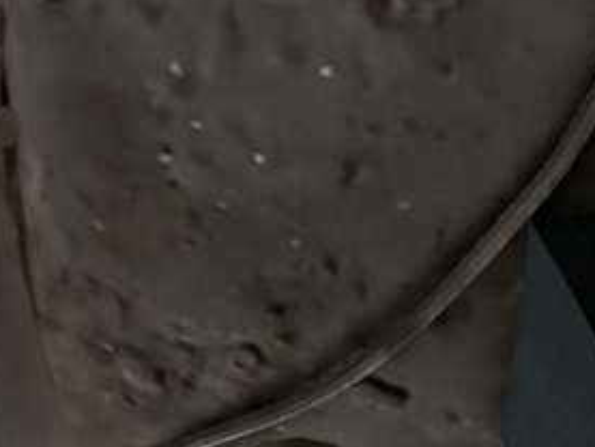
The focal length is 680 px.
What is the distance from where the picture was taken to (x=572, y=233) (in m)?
0.291

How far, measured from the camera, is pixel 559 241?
11.25 inches

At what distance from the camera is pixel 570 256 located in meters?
0.274

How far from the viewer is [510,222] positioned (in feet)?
0.969

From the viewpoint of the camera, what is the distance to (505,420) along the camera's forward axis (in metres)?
0.357

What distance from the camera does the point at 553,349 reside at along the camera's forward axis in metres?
0.275

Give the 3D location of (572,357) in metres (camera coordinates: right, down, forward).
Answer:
(0.108, 0.054, 0.250)

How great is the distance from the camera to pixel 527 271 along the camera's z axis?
31.4 centimetres

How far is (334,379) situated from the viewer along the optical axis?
0.340 meters

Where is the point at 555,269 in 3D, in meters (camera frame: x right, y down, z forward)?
(0.108, 0.021, 0.271)
